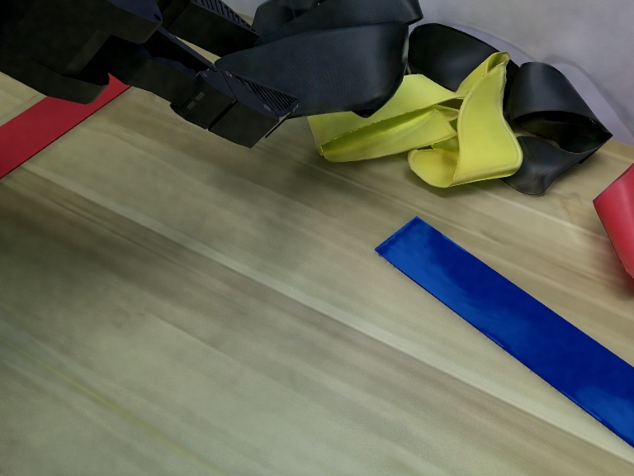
Looking at this photo, what's the depth of the black resistance band at pixel (x=541, y=106)?
[A] 31.5 inches
[B] 20.9 inches
B
Where along the depth axis is the yellow resistance band at pixel (x=407, y=115), counting from the camera?
[A] 193.5 inches
[B] 92.9 inches
[C] 44.5 inches
[D] 21.4 inches
D
Of the surface at (x=440, y=408) and the surface at (x=581, y=169), is the latter farther from the camera?
[A] Yes
[B] No
A
How far does the surface at (x=556, y=467) lie from the point of view of this shot?
[A] 14.2 inches
[B] 9.4 inches
A
